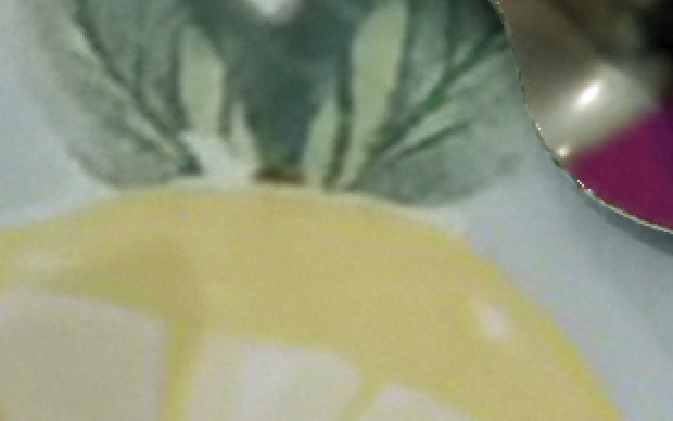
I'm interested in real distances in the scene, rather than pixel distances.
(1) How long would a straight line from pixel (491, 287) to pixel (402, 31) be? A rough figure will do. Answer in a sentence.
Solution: The 3D distance between pixel (491, 287) and pixel (402, 31) comes to 1 inch.
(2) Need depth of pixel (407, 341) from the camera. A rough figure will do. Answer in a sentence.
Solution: The depth of pixel (407, 341) is 22 inches.
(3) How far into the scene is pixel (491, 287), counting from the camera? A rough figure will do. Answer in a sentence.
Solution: Pixel (491, 287) lies at roughly 22 inches from the camera.
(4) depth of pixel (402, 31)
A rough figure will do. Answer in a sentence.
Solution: The depth of pixel (402, 31) is 22 inches.
